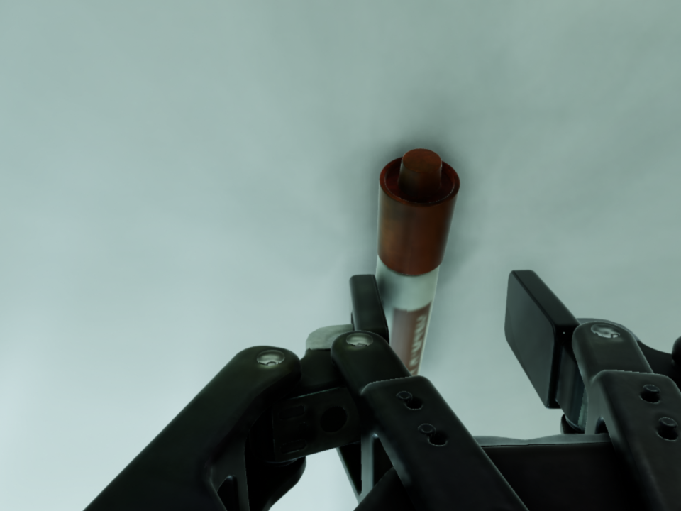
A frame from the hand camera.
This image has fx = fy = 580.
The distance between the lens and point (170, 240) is 16.2 cm.
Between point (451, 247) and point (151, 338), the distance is 10.4 cm.
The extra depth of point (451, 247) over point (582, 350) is 5.8 cm.
